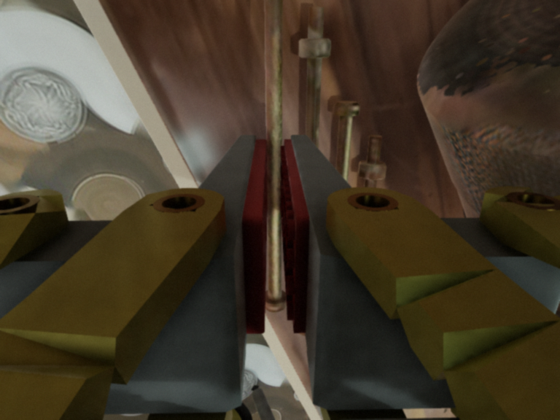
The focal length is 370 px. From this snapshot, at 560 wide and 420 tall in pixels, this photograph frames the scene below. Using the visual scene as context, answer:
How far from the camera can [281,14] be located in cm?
9.0

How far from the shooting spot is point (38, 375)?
20 mm

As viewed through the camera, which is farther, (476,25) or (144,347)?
(476,25)

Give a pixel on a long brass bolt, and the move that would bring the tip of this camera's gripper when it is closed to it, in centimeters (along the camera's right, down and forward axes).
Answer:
(321,49), offset (1.4, -3.7, 0.1)

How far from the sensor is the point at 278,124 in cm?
10.0

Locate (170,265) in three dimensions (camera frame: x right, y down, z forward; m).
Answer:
(-0.009, 0.005, 0.031)

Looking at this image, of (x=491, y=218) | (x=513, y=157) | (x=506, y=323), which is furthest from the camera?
(x=513, y=157)

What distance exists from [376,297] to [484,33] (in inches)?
3.76

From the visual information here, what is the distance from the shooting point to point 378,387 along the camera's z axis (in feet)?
0.160

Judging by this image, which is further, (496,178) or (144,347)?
(496,178)

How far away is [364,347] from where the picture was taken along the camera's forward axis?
46 millimetres

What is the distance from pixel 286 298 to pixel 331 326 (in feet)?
0.069

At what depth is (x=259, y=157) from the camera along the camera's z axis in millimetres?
86

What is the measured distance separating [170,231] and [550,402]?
0.031m

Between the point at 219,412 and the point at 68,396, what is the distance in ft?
0.119

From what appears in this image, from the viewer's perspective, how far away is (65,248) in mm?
43

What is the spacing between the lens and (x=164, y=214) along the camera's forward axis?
41 millimetres

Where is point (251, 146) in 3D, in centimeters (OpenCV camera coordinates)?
(-0.7, -1.6, 9.1)
